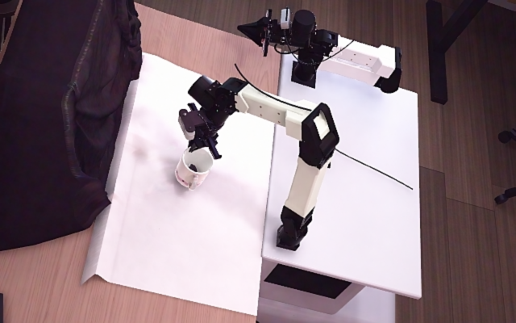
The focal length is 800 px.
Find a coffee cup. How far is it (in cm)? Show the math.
Position in the image: (206, 159)
Opposite edges: (181, 184), (204, 149)
Span in pixels = √((204 − 181)² + (184 − 149)²) = 42 px
Actual span ≈ 11.1 cm
Distance = focal length × actual span ÷ span in pixels = 800 × 11.1 ÷ 42 = 211.4 cm
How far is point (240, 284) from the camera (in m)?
2.011
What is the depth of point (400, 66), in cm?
234.5
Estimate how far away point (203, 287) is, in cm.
197.1
